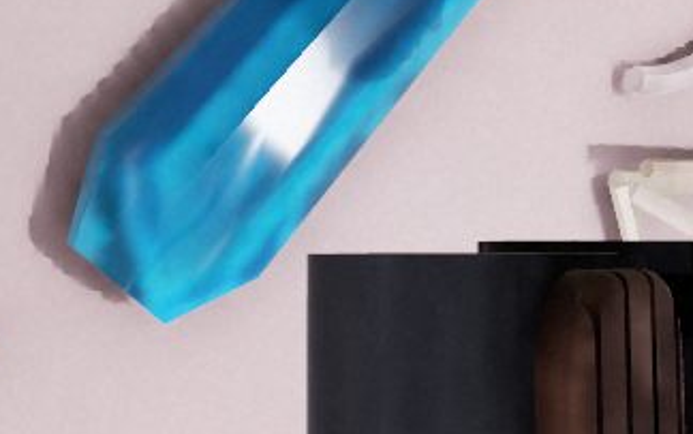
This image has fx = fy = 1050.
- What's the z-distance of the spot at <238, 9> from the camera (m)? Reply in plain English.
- The distance from the camera to the spot at <238, 9> is 0.147 metres.
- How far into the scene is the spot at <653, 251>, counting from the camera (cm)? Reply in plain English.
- Measured from the camera, the spot at <653, 251> is 7.0 centimetres away.
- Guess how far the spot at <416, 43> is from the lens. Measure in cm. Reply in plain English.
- The camera sees the spot at <416, 43> at a depth of 15.7 centimetres.
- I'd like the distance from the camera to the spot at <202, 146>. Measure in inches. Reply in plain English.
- In camera coordinates, the spot at <202, 146> has a depth of 5.6 inches.
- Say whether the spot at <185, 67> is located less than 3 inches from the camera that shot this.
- No.
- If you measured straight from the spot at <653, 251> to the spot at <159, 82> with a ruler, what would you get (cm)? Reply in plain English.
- A string stretched from the spot at <653, 251> to the spot at <159, 82> would measure 9.0 centimetres.
